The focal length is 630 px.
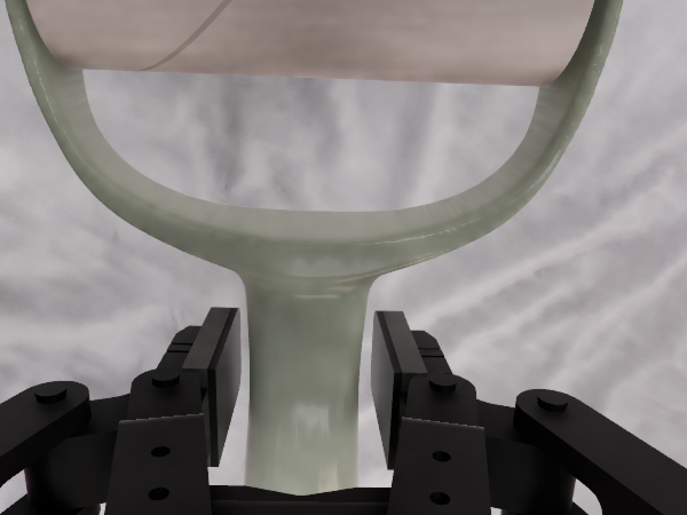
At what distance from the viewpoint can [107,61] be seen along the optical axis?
0.123 metres

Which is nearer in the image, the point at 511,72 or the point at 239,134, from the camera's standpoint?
the point at 511,72

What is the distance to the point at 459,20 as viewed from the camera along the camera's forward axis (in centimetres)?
11.4

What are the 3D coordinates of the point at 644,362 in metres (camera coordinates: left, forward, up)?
(-0.121, 0.255, -0.042)

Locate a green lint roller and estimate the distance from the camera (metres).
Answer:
(291,18), 0.113 metres

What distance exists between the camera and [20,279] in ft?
0.779

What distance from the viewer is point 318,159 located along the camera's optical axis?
0.767 feet

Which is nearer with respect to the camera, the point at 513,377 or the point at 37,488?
the point at 37,488

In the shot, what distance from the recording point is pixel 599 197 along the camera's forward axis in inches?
9.43

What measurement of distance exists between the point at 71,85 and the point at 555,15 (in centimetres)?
9.6

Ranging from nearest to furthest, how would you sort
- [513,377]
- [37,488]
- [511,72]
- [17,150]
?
1. [37,488]
2. [511,72]
3. [17,150]
4. [513,377]

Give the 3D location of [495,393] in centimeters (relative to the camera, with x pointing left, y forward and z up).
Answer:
(-6.2, 25.7, -5.6)

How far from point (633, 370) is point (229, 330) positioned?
0.614 ft

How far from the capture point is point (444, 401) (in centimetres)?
10.9

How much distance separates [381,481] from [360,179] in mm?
127

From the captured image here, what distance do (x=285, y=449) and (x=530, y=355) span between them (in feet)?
0.483

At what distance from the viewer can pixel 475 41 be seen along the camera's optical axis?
0.386 ft

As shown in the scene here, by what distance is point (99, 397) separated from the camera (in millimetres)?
248
